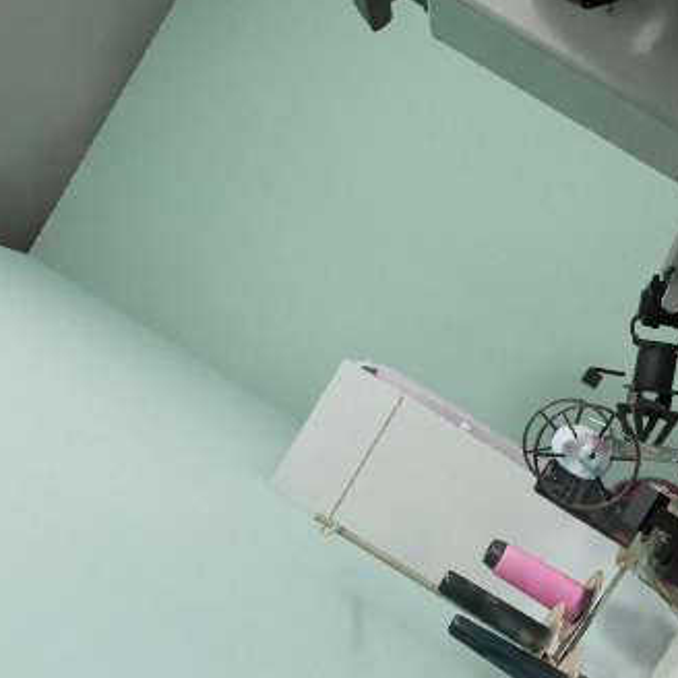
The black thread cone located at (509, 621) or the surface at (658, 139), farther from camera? Probably the black thread cone located at (509, 621).
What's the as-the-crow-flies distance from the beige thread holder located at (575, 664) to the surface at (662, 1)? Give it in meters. Roughly 0.8 meters in a straight line.
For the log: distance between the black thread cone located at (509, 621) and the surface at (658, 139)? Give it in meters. About 0.7 meters.
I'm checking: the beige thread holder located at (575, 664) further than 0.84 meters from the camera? Yes
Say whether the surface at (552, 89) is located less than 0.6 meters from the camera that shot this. No
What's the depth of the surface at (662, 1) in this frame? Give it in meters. Depth: 1.1 meters.
